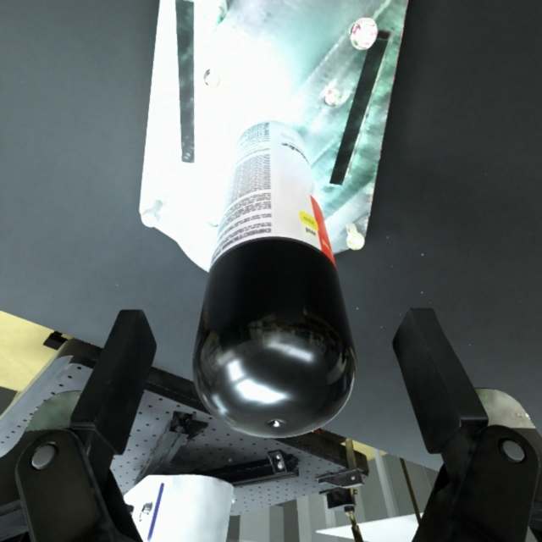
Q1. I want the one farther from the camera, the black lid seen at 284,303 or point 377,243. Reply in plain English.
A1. The more distant is point 377,243.

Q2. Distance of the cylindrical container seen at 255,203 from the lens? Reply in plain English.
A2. Around 130 mm.

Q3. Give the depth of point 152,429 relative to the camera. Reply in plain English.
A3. Depth: 536 mm.

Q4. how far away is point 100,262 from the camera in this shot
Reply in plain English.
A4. The camera is 319 mm from point 100,262.

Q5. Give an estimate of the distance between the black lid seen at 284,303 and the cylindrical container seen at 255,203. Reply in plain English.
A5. About 56 mm, straight-line.

